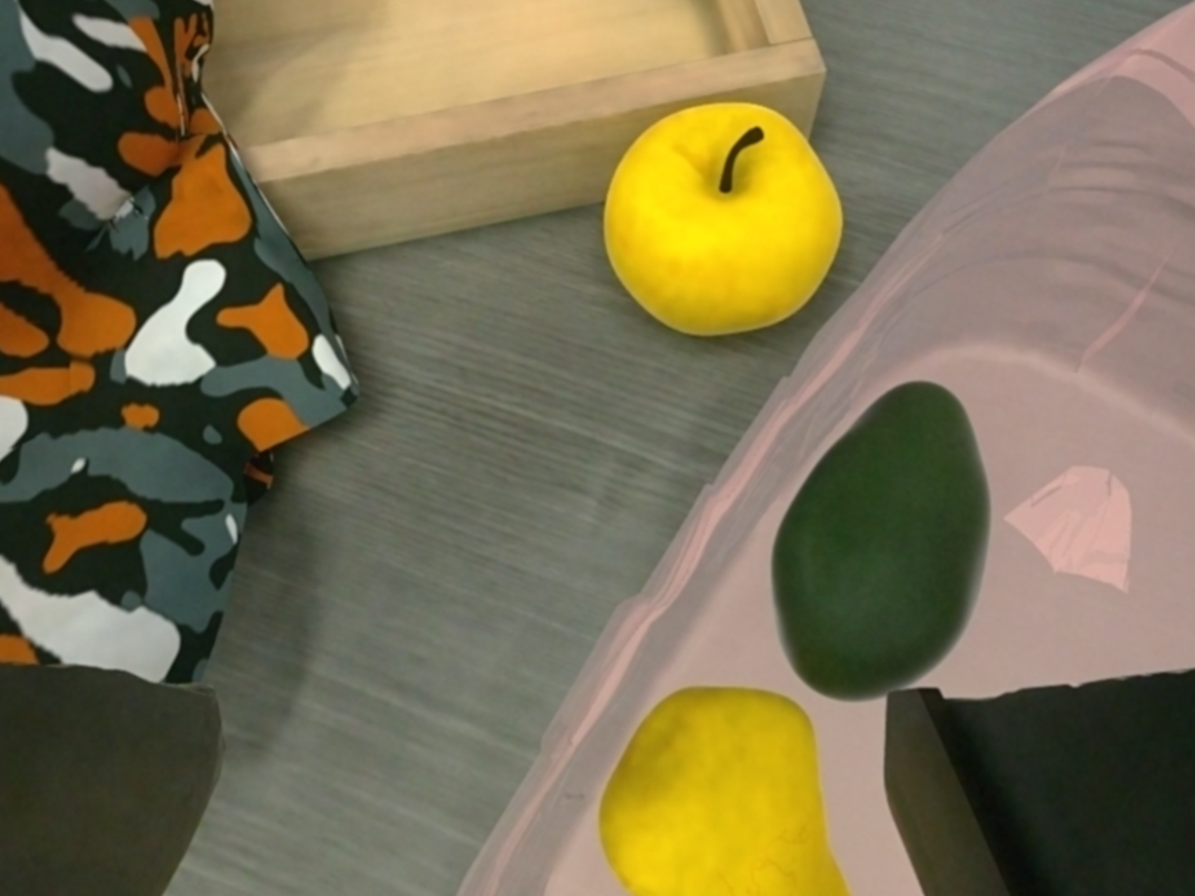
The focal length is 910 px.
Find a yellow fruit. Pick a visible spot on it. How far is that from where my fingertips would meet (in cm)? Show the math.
Where the fingertips would meet: pixel (549, 670), depth ≈ 10.5 cm
Yellow fruit: pixel (706, 216), depth ≈ 27.7 cm
Forward = object depth − fingertip depth = 27.7 − 10.5 = 17.2 cm
Right of the fingertips ≈ 3.6 cm
Down from the fingertips ≈ -8.1 cm
Total distance = √(forward² + right² + down²) = √(17.2² + 3.6² + (-8.1)²) = 19.3 cm
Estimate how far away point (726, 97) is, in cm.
31.8
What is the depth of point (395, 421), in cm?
33.0
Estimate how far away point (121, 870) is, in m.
0.09
